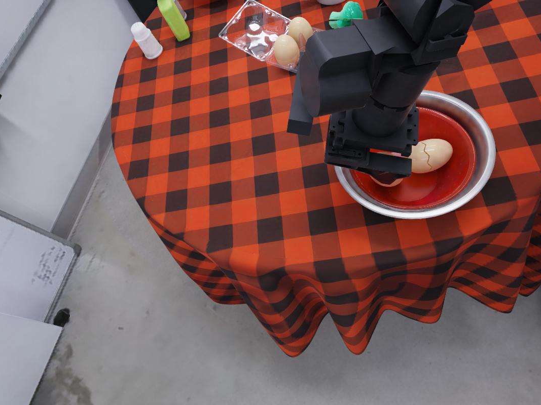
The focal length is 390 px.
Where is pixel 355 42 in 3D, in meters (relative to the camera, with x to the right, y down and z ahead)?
(0.071, -0.133, 0.325)

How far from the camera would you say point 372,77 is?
13.10 inches

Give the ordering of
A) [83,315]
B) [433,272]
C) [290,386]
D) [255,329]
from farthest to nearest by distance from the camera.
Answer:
[83,315], [255,329], [290,386], [433,272]

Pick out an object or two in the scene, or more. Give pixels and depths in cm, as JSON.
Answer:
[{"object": "green bottle", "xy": [175, 25], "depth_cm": 83.2}, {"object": "white shaker", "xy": [140, 38], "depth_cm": 82.5}, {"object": "egg", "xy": [282, 48], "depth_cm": 68.9}]

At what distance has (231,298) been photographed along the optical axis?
3.561ft

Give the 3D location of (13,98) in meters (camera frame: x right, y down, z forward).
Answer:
(-0.910, -0.369, 1.404)

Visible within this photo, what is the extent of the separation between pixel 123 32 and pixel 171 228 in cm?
157.4

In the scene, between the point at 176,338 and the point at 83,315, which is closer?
the point at 176,338

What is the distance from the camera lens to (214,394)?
4.041 feet

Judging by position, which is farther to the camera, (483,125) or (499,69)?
(499,69)

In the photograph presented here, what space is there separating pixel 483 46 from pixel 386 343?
0.852 m

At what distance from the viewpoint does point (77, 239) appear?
5.454 feet

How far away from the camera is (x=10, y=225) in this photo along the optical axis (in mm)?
1374

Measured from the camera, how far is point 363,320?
69.3cm

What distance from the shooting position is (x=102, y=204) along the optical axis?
171.1 centimetres

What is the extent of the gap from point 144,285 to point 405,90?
1.329 metres

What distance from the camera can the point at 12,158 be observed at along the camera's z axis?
142.0 centimetres

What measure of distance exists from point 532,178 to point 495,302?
368 millimetres
